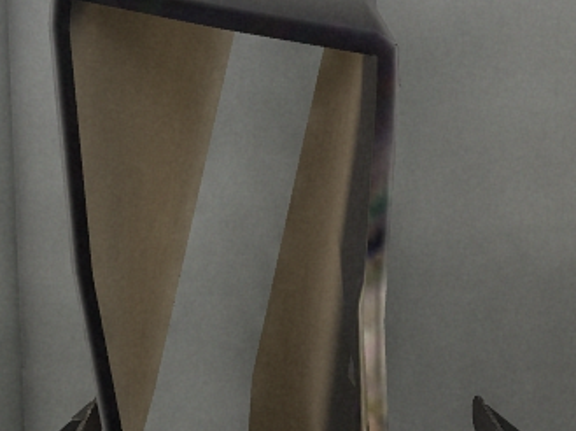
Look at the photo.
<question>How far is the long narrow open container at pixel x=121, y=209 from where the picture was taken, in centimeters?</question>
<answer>12.7 centimetres.</answer>
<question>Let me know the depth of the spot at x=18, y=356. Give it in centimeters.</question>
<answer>39.0 centimetres.</answer>
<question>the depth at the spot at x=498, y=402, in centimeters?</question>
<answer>34.2 centimetres.</answer>
